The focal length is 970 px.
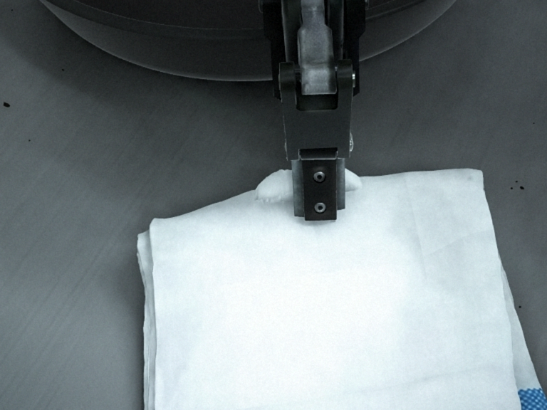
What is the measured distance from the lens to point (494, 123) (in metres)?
0.502

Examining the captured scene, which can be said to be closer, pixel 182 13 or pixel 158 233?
pixel 158 233

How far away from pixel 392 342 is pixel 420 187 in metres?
0.067

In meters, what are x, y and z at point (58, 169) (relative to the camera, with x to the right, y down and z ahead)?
(-0.110, -0.018, 0.496)

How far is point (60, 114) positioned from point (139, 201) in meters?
0.083

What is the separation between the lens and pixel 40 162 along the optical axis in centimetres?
50.0

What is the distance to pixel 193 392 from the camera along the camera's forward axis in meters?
0.382

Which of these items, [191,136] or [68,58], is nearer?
[191,136]

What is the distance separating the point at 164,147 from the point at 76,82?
3.01 inches

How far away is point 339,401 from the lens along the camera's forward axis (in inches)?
14.85

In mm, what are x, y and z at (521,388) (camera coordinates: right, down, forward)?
(99, 73, 386)

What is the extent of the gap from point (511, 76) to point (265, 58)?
13.9 cm

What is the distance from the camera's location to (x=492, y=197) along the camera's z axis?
18.41 inches

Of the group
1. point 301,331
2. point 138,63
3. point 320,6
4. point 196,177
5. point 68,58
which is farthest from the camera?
point 68,58

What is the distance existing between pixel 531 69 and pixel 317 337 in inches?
8.89

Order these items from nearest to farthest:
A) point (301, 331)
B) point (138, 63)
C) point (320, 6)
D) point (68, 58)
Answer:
1. point (320, 6)
2. point (301, 331)
3. point (138, 63)
4. point (68, 58)

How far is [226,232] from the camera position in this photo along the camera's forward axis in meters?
0.411

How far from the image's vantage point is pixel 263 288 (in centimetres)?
39.4

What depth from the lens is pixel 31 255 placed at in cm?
45.8

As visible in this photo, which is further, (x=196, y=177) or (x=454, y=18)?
(x=454, y=18)

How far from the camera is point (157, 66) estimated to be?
514 millimetres

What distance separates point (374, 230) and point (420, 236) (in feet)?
0.066

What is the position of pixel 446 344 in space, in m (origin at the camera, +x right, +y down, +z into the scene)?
(0.068, 0.054, 0.380)
